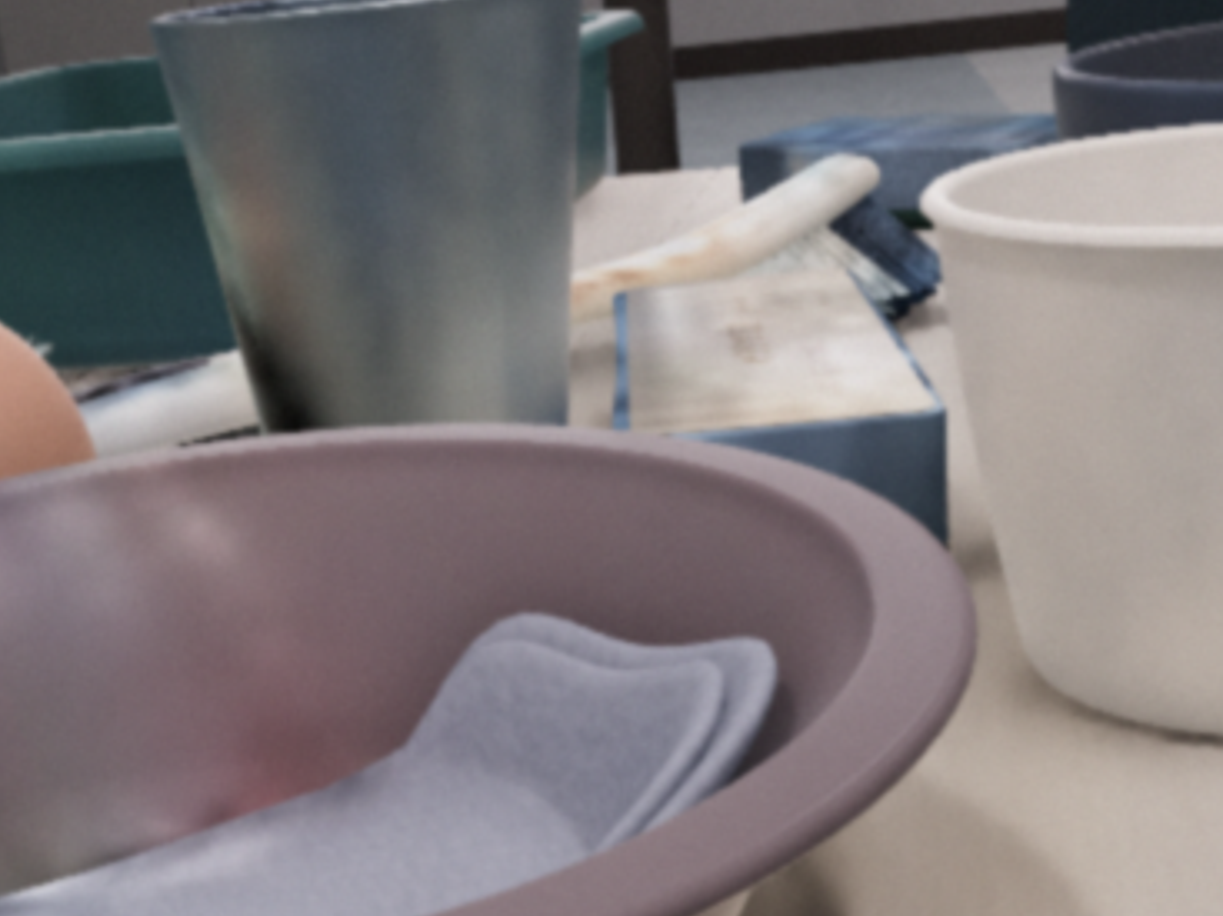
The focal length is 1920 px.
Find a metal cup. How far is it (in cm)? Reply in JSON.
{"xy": [418, 154], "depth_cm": 29.3}
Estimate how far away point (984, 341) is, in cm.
25.9
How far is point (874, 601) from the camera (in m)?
0.191
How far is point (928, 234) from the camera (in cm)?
63.5
